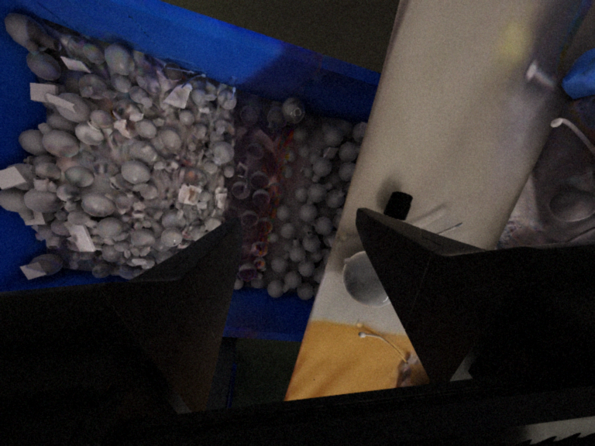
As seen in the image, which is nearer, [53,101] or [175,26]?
[175,26]

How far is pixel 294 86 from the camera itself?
314mm

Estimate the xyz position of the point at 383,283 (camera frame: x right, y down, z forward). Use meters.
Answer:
(0.037, 0.026, 0.090)

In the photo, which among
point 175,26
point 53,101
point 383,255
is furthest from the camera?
point 53,101

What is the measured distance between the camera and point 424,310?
0.224 ft

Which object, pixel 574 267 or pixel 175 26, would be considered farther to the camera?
pixel 175 26

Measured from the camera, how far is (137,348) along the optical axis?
4.3 centimetres

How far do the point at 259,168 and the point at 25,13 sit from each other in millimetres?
336

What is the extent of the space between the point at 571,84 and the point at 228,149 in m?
0.343

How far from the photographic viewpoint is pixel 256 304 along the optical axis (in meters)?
0.394

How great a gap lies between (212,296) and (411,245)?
7.0cm

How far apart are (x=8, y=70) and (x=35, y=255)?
25.7cm

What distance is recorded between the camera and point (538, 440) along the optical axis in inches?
1.24

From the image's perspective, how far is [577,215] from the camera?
14.1 centimetres

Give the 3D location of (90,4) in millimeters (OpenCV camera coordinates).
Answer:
(-218, -230, 221)

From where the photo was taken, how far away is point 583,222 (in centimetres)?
14.3

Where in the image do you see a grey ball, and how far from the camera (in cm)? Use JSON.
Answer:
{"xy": [294, 109], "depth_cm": 33.4}

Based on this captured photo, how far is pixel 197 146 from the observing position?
34.5cm
